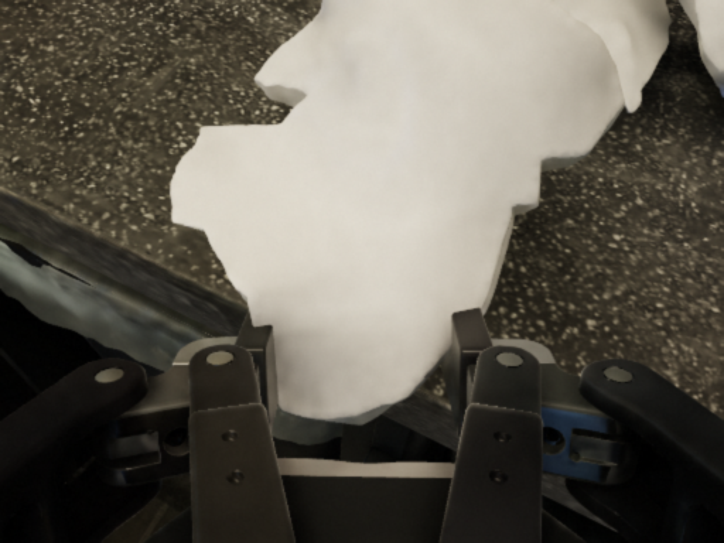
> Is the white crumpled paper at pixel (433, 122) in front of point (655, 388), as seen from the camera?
no
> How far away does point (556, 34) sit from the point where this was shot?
It's roughly 14 cm from the lens.
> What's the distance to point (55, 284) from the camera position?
Depth: 51 cm.
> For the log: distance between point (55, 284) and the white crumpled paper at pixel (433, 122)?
Best guess: 44 cm.
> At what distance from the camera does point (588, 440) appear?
Depth: 12 cm.
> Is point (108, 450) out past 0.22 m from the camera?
no
